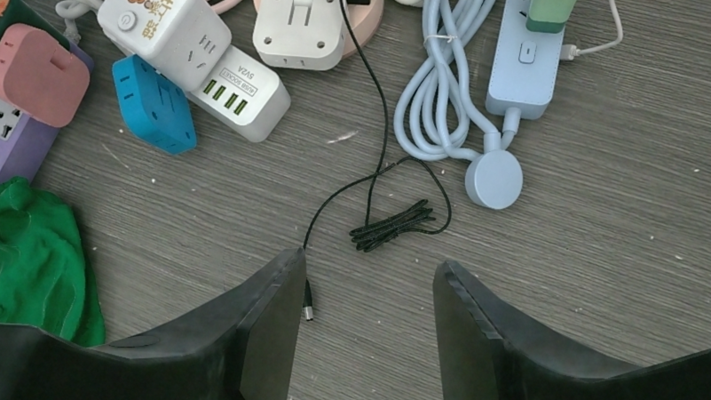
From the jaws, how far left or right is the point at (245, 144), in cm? left 10.3
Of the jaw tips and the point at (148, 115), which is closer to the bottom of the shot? the jaw tips
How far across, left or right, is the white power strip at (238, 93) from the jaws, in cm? left 10.3
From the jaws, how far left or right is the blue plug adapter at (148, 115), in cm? left 14.9
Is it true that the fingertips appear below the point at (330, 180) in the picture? yes
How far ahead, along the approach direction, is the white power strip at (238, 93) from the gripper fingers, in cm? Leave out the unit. 22.2
